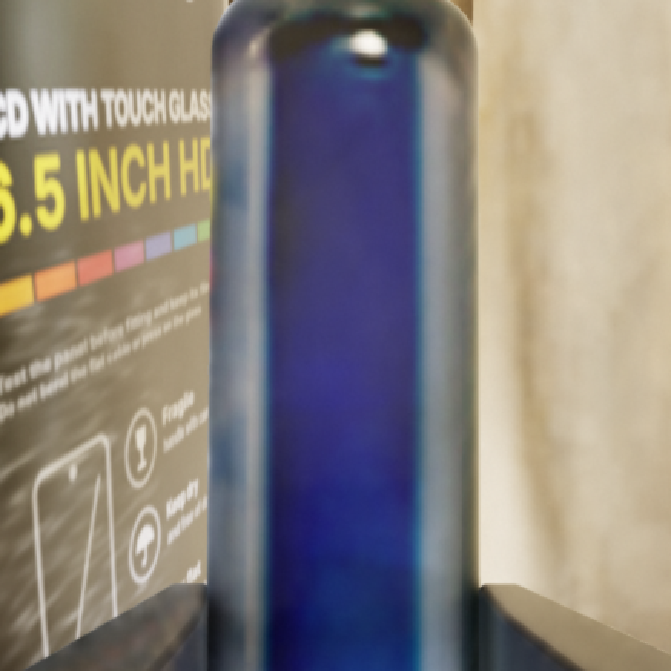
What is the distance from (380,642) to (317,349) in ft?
0.097

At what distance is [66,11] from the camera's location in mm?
113

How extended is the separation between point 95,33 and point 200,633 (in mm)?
68

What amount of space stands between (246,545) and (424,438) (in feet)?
0.068

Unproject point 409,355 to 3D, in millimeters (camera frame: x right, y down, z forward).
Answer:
(7, 2, 105)

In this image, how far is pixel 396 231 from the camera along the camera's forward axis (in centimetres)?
10.6

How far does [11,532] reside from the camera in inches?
4.20

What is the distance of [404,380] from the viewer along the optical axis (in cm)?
10.5

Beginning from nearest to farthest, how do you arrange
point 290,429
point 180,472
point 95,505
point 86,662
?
point 86,662
point 290,429
point 95,505
point 180,472

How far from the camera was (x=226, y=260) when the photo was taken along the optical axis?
0.105 meters

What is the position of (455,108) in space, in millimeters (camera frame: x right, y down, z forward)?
(12, -24, 111)

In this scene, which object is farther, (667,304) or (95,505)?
(95,505)

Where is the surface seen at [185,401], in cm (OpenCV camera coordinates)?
(-2.2, 1.0, 15.1)

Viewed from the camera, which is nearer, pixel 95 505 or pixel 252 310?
pixel 252 310

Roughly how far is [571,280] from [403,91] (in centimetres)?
3.1

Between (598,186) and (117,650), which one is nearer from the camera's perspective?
(117,650)

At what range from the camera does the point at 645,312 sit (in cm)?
10.0

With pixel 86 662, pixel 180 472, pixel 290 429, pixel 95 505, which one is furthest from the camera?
pixel 180 472

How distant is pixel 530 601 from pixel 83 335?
0.189 ft

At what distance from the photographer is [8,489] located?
0.347ft

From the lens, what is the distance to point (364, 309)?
4.13 inches

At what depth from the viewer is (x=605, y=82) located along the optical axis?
11.0 cm

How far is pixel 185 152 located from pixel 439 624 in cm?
7.6
